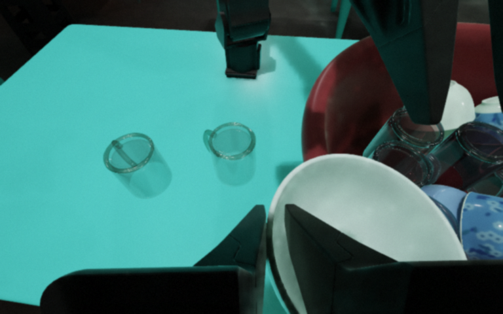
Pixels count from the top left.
Tell me how wide the clear glass located at [240, 154] is. Give it in millimetres. Reply in plain English.
The width across the clear glass located at [240, 154] works out to 62 mm.

Actual length of the clear glass located at [240, 154], please. Give it in millimetres. Reply in plain English.
A ruler laid along the clear glass located at [240, 154] would read about 94 mm.

